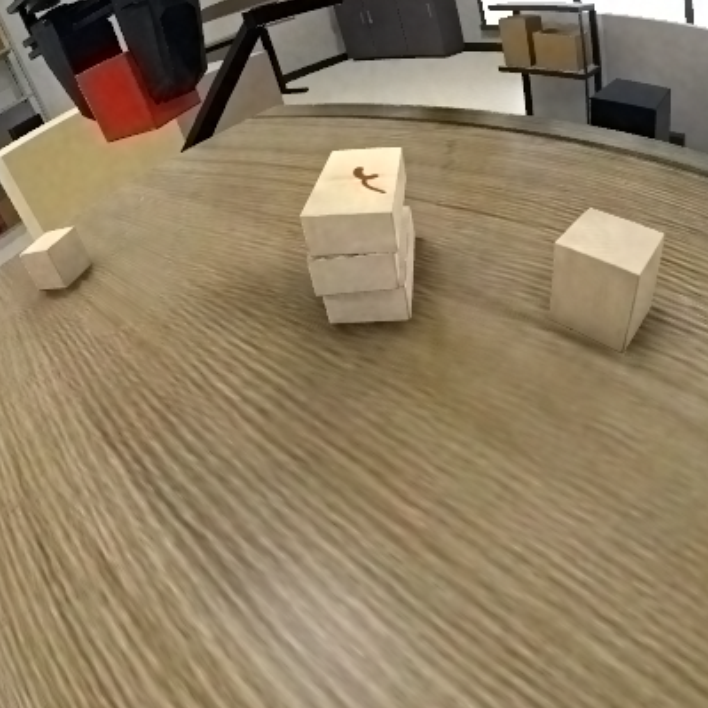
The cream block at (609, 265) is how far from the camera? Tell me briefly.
12.6 centimetres or so.
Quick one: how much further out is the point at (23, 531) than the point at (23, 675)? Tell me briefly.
Depth difference is 3.8 centimetres.
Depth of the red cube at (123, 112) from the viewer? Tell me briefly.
It's 14.0 centimetres away.
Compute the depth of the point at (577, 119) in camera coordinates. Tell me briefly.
159.7 centimetres from the camera.
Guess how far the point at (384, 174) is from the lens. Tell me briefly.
Around 16.1 centimetres.
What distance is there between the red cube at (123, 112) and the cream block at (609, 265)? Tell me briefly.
That's roughly 16.5 centimetres.
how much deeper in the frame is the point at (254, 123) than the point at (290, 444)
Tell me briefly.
It's 30.8 centimetres deeper.
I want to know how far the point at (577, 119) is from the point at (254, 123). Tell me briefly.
166.1 centimetres or so.
